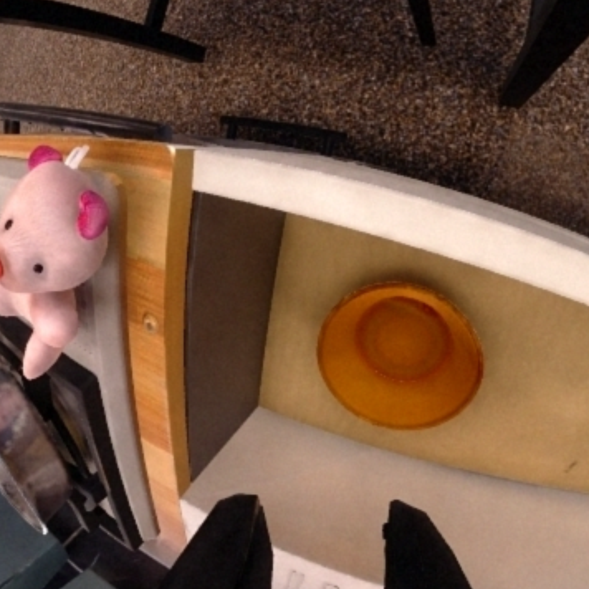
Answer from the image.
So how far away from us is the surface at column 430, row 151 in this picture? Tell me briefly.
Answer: About 533 millimetres.
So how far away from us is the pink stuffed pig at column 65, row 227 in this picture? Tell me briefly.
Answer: About 84 millimetres.
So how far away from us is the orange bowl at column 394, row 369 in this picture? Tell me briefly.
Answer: About 193 millimetres.
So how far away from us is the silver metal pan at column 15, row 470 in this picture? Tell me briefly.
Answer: About 109 millimetres.
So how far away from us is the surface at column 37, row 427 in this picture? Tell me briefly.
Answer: About 125 millimetres.
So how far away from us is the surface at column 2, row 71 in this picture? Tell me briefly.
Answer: About 964 millimetres.
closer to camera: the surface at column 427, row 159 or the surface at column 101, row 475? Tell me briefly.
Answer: Looks like the surface at column 101, row 475.
